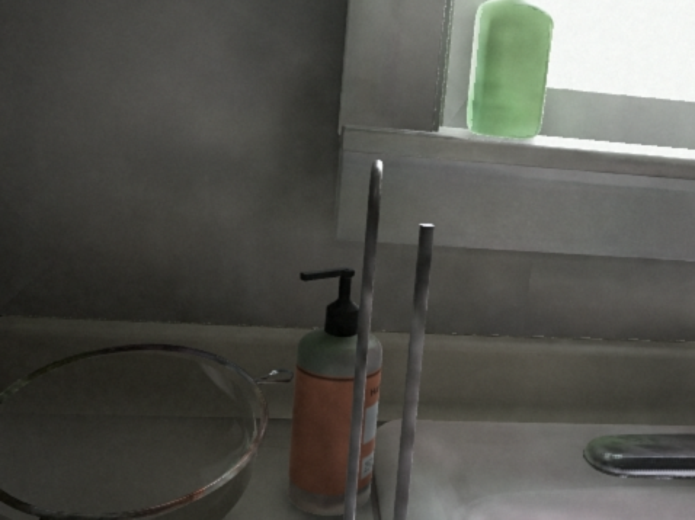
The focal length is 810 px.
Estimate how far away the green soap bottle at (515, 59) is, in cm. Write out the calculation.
Real span ≈ 7.1 cm
Opposite edges: (472, 54), (549, 63)
Apparent span = √((549 - 472)² + (63 - 54)²) = 78 px
Depth = focal length · real span / apparent span = 810 · 7.1 / 78 = 73.7 cm
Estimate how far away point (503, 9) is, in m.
0.739
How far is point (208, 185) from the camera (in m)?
0.741
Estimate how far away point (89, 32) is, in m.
0.695
